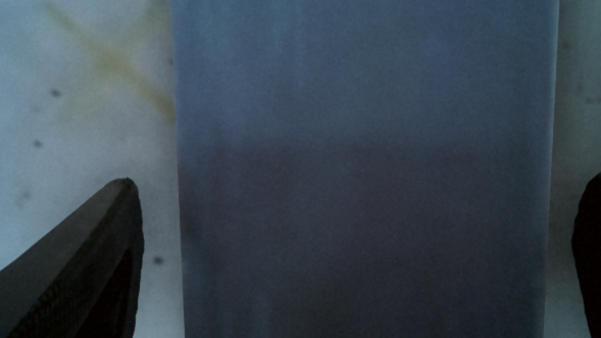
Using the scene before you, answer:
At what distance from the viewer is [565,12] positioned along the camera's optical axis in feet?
0.415

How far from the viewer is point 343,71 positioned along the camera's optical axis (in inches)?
3.66

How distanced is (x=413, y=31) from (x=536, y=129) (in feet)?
0.076

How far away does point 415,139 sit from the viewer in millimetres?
94

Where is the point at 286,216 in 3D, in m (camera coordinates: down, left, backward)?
(0.007, 0.002, -0.097)

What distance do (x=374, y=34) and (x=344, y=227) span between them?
0.027 m

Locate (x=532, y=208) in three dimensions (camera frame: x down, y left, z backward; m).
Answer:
(0.006, -0.034, -0.099)

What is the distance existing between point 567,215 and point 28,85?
10.8 cm

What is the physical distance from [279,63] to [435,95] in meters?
0.022

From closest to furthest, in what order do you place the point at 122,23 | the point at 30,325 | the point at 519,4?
the point at 30,325, the point at 519,4, the point at 122,23

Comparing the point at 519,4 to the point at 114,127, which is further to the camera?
the point at 114,127

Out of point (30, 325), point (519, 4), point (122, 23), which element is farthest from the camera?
point (122, 23)

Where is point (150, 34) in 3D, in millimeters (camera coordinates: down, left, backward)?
(-26, 29, -128)

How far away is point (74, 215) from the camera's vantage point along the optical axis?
0.097m

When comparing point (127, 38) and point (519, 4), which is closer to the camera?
point (519, 4)

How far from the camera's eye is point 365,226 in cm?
9.7

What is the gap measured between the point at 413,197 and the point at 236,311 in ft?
0.102

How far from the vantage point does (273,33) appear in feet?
0.303

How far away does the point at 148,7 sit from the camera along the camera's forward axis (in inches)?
5.00

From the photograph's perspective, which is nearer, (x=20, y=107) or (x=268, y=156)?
(x=268, y=156)

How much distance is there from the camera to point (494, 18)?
9.2cm

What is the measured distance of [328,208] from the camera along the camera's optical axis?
0.096 m

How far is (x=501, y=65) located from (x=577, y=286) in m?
0.063
